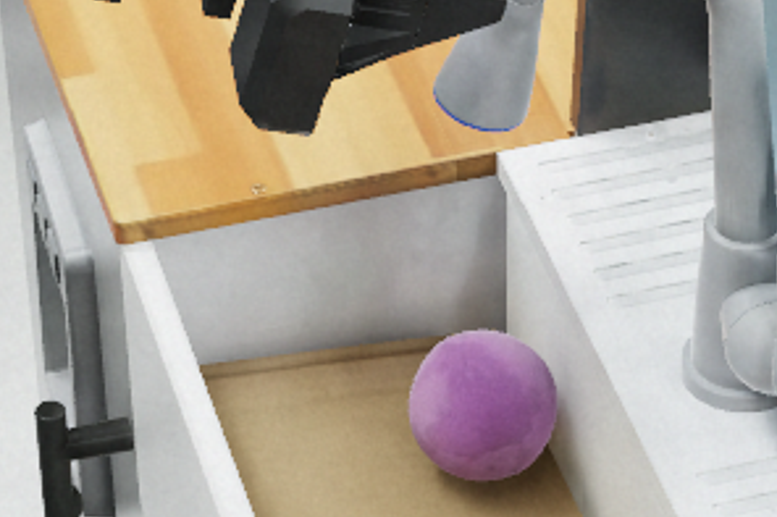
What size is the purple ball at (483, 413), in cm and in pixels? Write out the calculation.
Actual span ~ 6.1 cm
Opposite edges: (483, 331), (483, 479)
Span in the image = 479 - 331 = 148 px
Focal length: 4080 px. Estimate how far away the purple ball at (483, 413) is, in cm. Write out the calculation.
Distance from the camera = focal length * actual span / span in the image = 4080 * 6.1 / 148 = 168.2 cm
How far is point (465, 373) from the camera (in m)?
1.667
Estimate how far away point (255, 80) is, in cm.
141.3
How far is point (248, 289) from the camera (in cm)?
171.6
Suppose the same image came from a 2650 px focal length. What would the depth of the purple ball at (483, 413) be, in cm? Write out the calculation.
Distance from the camera = focal length * actual span / span in the image = 2650 * 6.1 / 148 = 109.2 cm
